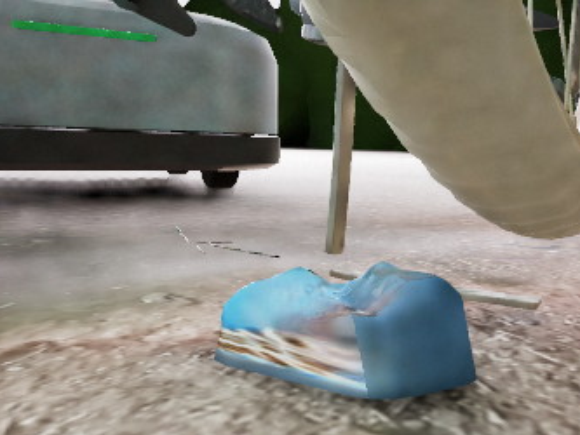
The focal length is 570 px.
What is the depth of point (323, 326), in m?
0.20
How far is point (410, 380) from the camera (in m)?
0.20
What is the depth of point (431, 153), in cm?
15.9
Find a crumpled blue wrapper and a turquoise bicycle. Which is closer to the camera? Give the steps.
Crumpled blue wrapper: pixel (286, 314), depth: about 21.3 cm
Turquoise bicycle: pixel (549, 178), depth: about 17.4 cm
Depths: 17.4 < 21.3
Answer: turquoise bicycle
